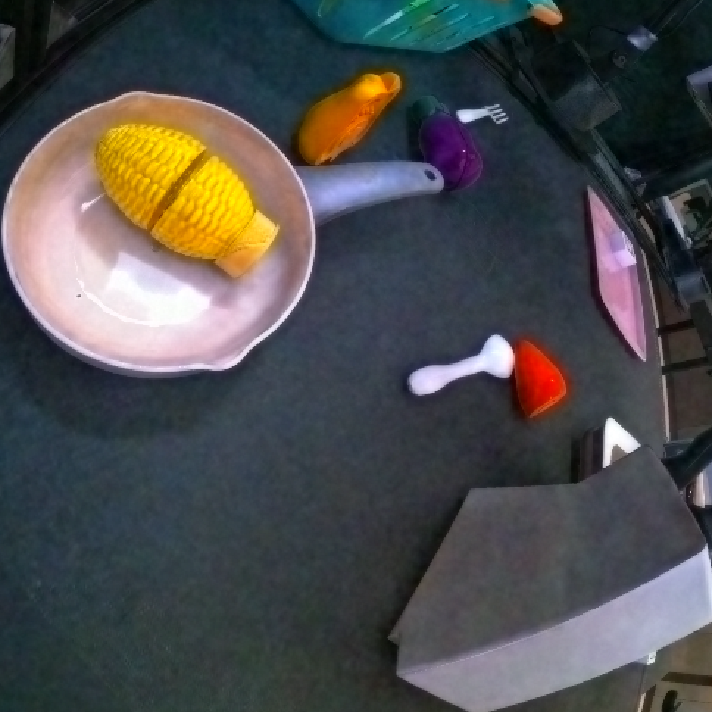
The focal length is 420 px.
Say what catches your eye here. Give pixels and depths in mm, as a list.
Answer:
- pink tray (608, 277): 449 mm
- toy corn cob (224, 218): 138 mm
- white knife block (522, 611): 129 mm

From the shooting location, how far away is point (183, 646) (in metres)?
0.119

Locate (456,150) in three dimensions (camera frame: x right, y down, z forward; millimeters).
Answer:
(62, -133, 243)

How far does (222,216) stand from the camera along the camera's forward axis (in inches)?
5.41

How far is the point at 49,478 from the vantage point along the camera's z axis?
0.368 feet

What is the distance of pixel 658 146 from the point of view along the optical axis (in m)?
0.630

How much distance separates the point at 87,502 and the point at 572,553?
18.2cm

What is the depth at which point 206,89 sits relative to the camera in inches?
7.48

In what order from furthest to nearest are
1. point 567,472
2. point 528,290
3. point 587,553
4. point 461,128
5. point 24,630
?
point 528,290
point 567,472
point 461,128
point 587,553
point 24,630

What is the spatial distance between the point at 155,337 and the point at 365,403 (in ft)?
0.324

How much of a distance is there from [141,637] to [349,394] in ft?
0.444

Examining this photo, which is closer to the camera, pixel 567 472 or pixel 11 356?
pixel 11 356

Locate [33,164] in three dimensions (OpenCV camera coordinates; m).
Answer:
(-0.112, -0.072, 0.107)

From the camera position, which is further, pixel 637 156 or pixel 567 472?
pixel 637 156

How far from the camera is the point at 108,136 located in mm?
120

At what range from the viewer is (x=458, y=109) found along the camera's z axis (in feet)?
1.113

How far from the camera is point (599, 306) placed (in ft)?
1.338

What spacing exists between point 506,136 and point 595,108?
20.0 centimetres
